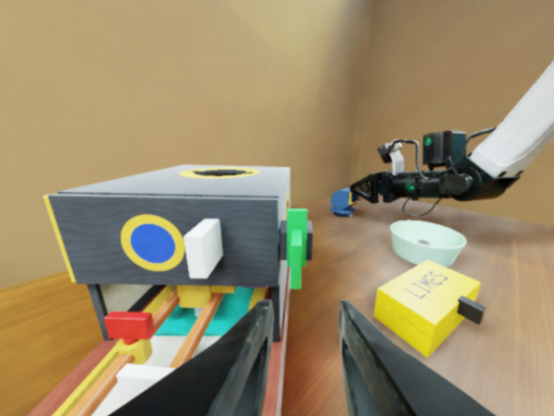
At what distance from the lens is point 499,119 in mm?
522

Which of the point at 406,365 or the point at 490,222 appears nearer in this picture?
the point at 406,365

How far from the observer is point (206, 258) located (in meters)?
0.124

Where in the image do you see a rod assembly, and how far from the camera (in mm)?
[121,323], 137 mm

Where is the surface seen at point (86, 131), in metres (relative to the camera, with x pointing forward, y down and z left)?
(0.362, -0.113, 0.273)

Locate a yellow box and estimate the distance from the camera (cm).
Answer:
[413,301], 21.5 cm

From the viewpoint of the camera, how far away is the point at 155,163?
1.399 ft

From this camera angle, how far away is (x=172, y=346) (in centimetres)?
17.8

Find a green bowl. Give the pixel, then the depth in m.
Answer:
(406,234), 0.416 m

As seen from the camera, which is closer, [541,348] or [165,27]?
[541,348]

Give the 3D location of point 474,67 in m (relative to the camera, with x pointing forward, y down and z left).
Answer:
(0.543, -0.396, -0.564)

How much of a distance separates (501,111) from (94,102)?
90.0 centimetres

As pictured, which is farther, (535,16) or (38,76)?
(535,16)

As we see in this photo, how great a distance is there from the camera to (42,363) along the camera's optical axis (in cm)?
23.3

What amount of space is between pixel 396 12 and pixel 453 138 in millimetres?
621

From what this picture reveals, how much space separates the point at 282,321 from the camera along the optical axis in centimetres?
19.2

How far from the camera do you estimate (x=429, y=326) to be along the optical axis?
19.0 cm

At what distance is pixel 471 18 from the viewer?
20.90 inches

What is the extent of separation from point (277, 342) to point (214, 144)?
0.415 metres

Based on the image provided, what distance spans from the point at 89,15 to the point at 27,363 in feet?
1.386
